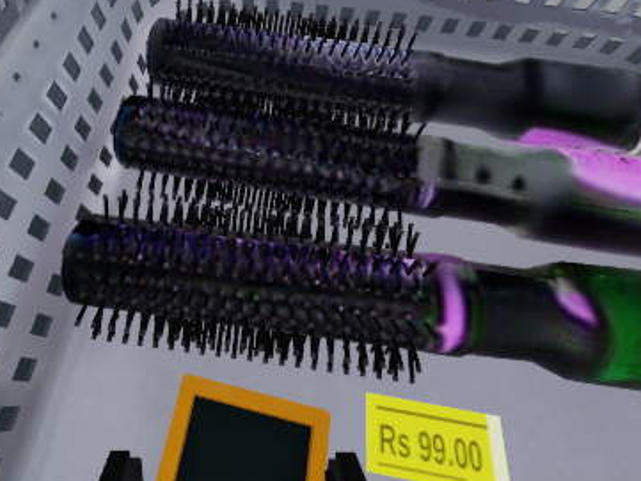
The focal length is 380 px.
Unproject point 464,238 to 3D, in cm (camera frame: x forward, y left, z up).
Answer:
(16.2, -4.9, 0.4)

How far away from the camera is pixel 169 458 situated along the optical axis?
3.82 inches

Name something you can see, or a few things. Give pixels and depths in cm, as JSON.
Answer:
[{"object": "black hairbrush", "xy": [379, 286], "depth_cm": 11.2}]

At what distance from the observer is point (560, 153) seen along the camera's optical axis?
14.1cm

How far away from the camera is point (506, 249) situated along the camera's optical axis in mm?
164

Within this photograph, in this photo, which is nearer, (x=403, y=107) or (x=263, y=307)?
(x=263, y=307)

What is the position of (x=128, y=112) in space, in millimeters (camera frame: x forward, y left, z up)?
(110, 65, 43)

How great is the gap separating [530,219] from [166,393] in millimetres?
128

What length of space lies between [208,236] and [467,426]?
0.318 feet

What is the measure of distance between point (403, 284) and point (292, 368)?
47mm

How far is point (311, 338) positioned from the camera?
0.357ft

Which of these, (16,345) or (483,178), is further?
(483,178)

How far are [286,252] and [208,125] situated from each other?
0.05m

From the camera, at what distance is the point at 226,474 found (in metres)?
0.10

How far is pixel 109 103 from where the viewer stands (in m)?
0.12

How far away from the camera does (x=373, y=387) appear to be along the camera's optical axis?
136mm

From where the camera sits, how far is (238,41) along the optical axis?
13.0 cm

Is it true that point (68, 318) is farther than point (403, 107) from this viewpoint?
No
